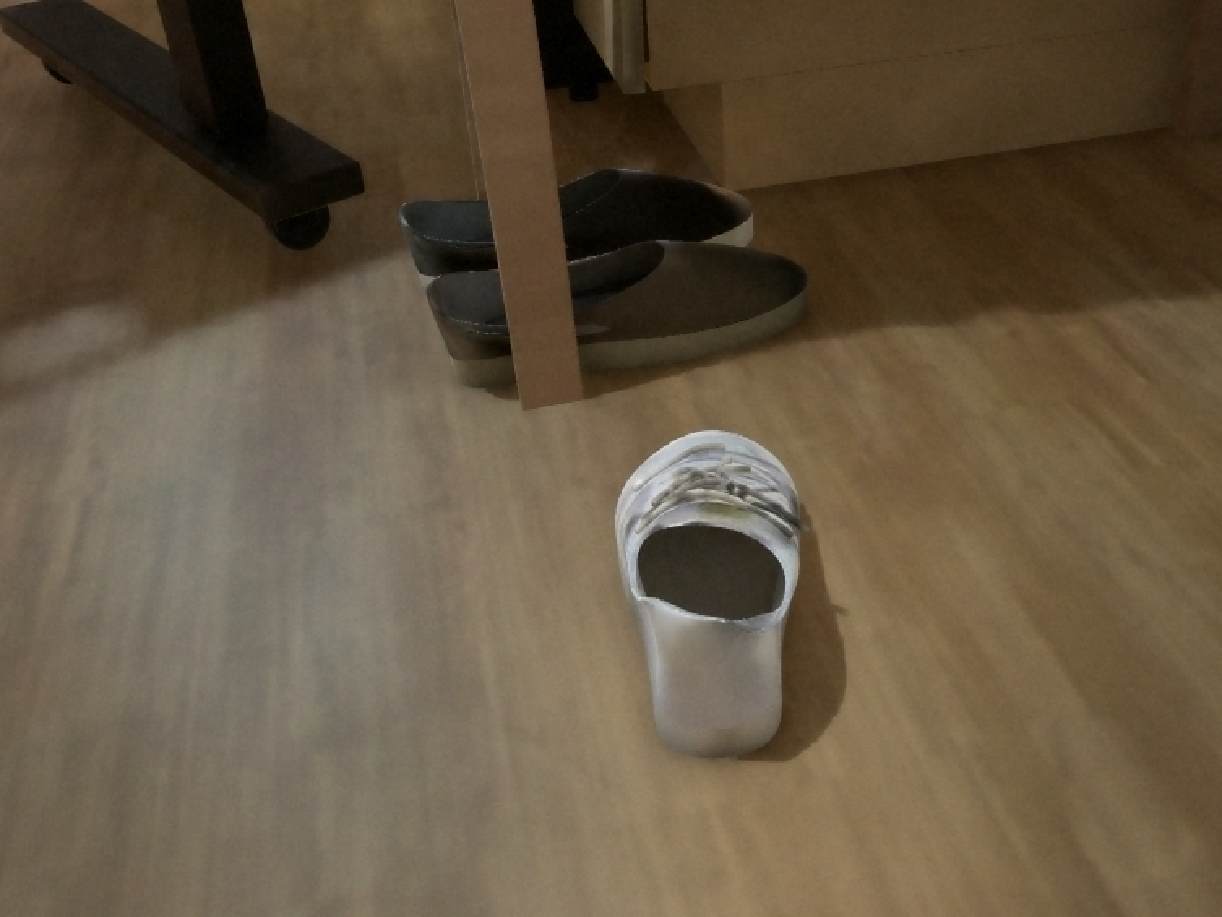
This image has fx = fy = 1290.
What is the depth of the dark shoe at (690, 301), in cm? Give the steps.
Actual span ≈ 8.2 cm
Opposite edges: (683, 241), (698, 358)
Span in the image = √((698 − 683)² + (358 − 241)²) = 118 px
Depth = focal length × actual span ÷ span in the image = 1290 × 8.2 ÷ 118 = 89.6 cm
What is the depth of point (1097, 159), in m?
1.154
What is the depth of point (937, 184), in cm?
112.5
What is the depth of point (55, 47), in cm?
127.3
